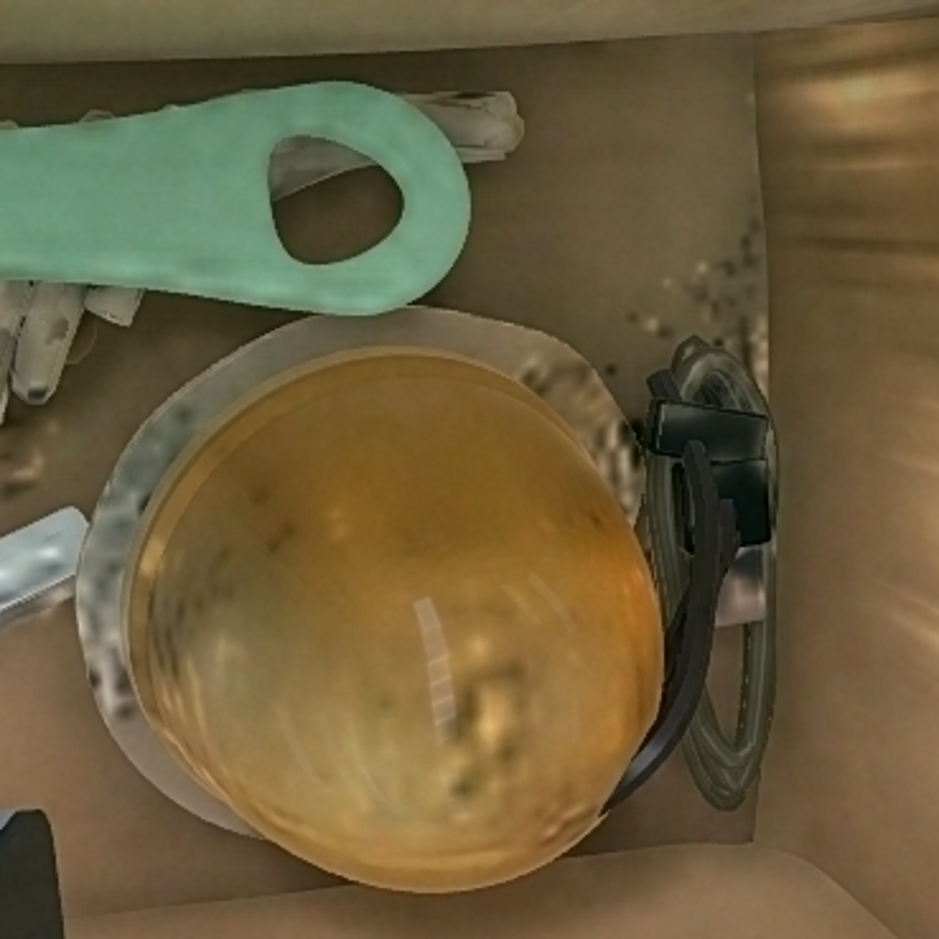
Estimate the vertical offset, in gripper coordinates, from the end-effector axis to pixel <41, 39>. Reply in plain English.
It's 3.1 inches up.
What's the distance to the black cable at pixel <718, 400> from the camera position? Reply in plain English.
The black cable sits about 10.3 inches away.
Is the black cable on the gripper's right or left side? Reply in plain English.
Right, that's it.
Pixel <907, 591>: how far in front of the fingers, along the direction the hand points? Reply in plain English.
Roughly 3.0 inches.
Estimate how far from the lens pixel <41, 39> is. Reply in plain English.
Approximately 8.0 inches.
